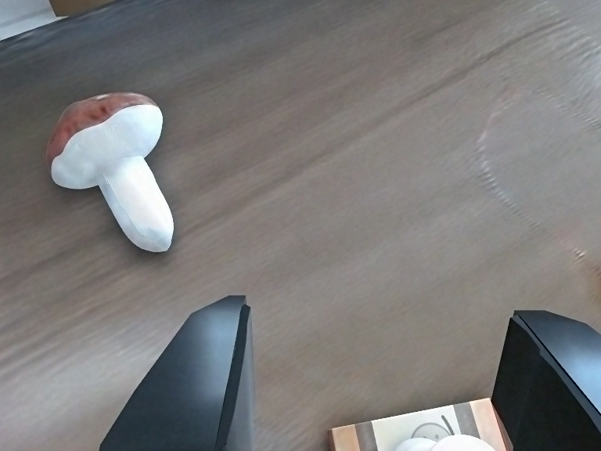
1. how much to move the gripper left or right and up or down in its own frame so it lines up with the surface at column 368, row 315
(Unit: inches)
0.7 inches right / 3.2 inches down
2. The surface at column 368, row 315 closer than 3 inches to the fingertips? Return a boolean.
false
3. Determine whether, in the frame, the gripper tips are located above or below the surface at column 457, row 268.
below
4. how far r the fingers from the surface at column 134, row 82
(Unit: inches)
9.6 inches
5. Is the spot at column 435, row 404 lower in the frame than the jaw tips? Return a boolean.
true
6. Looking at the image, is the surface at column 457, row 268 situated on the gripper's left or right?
right
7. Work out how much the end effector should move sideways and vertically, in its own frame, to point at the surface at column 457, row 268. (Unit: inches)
2.6 inches right / 2.7 inches down
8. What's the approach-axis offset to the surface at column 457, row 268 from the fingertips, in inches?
5.6 inches
